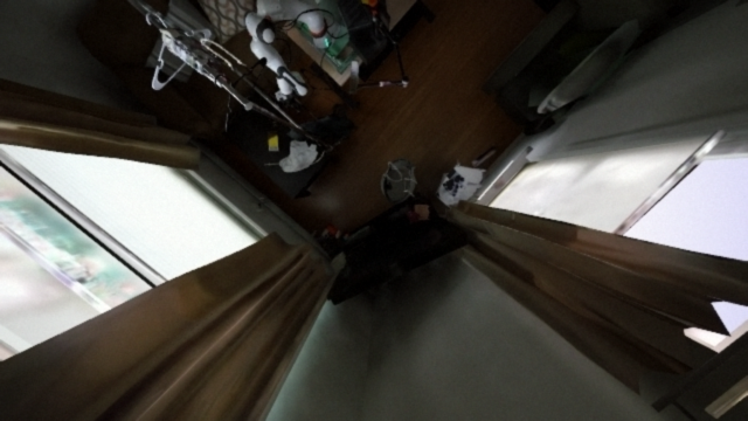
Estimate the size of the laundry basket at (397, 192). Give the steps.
Physical size: about 40.7 cm
Edges: (395, 160), (401, 202)
Size in the image = sqrt((401 - 395)^2 + (202 - 160)^2) = 42 px
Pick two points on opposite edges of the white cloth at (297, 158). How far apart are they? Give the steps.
Physical size: about 29.8 cm
Edges: (290, 171), (307, 143)
Size in the image = sqrt((307 - 290)^2 + (171 - 143)^2) = 33 px
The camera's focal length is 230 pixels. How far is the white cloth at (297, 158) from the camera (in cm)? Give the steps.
Distance = focal length * physical size / size in the image = 230 * 29.8 / 33 = 207.7 cm
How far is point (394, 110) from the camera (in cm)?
248.6
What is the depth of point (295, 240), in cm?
240.8
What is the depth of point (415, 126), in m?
2.494
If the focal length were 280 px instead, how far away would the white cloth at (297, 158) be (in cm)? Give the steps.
Distance = focal length * physical size / size in the image = 280 * 29.8 / 33 = 252.8 cm
